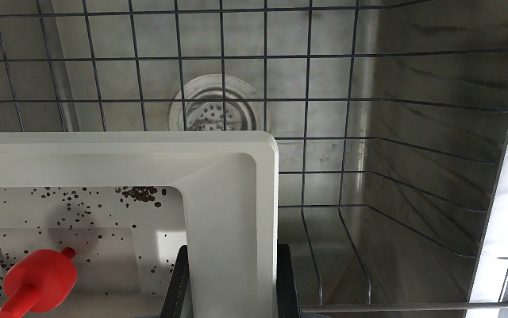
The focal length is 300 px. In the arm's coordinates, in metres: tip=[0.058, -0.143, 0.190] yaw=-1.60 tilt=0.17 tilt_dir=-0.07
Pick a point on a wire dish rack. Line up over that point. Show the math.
Wire dish rack: pixel (494, 305)
Going straight down, the gripper lands at: (246, 130)
Offset right in the picture ≈ 0.157 m
Offset up in the picture ≈ -0.070 m
Picture right, in the arm's axes = (cos(yaw), sin(yaw)) = (cos(-1.60), sin(-1.60)) = (-0.029, -1.000)
Picture up, in the arm's axes = (-sin(yaw), cos(yaw)) = (1.000, -0.029)
Move = offset right · picture right + offset up · picture up = 0.157 · (-0.029, -1.000) + (-0.070) · (1.000, -0.029) = (-0.075, -0.155) m
Target = tip + move = (0.058, -0.143) + (-0.075, -0.155) = (-0.017, -0.298) m
Length of the move = √((-0.075)² + (-0.155)²) = 0.172 m
Lined up before moving (within 0.02 m)? 0.172 ≥ 0.02, so no
